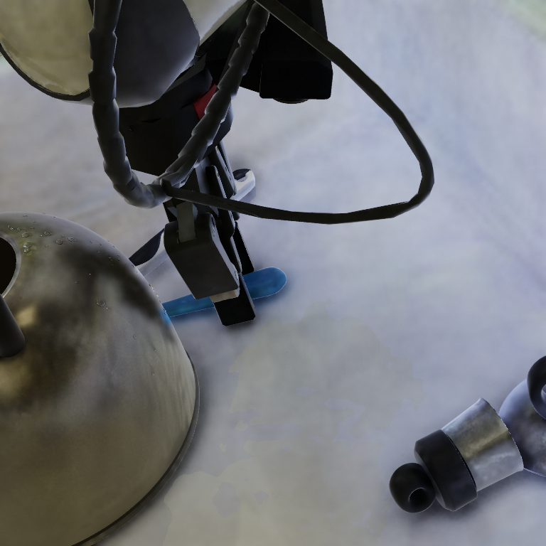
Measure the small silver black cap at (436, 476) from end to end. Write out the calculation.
True size ≈ 6.5 cm
Endpoints: (396, 503), (508, 429)
Size in pixels = √((508 − 396)² + (503 − 429)²) = 134 px
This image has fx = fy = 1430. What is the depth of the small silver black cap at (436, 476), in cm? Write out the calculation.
Distance = focal length × true size / size in pixels = 1430 × 6.5 / 134 = 69.4 cm
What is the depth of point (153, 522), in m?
0.768
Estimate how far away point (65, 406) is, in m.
0.723
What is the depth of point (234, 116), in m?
0.958
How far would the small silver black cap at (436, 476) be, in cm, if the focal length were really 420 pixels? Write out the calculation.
Distance = focal length × true size / size in pixels = 420 × 6.5 / 134 = 20.4 cm
